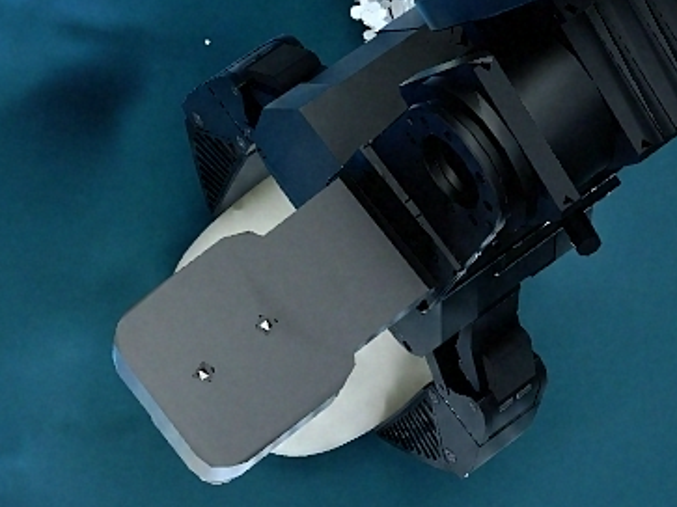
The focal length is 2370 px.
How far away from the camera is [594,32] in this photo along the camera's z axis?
54.2 cm

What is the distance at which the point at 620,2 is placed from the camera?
54.4cm

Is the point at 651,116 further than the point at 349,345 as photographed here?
No

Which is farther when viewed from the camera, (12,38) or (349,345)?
(12,38)

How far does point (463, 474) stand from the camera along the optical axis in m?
0.74

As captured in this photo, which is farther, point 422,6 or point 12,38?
point 12,38

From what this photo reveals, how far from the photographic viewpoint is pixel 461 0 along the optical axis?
0.53 metres

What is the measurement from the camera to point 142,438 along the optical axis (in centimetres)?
80.7

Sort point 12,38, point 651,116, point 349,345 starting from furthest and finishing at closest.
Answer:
point 12,38, point 349,345, point 651,116

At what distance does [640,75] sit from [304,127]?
11.4cm

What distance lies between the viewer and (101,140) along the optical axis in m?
0.82

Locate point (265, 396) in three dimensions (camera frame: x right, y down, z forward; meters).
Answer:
(-0.018, 0.035, 0.580)

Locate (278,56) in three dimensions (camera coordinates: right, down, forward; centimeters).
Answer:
(-1.8, -5.8, 70.2)

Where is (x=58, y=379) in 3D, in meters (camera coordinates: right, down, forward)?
(-0.096, 0.043, 0.810)

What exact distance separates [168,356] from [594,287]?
26.7cm

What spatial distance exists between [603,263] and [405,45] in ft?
0.66

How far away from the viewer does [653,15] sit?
0.55 m

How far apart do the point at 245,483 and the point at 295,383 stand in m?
0.23

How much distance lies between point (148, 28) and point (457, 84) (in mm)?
302

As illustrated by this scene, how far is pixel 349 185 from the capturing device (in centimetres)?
59.4

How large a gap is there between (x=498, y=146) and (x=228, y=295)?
88 millimetres

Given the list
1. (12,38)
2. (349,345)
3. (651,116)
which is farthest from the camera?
(12,38)

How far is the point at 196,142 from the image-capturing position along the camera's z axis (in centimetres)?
76.2
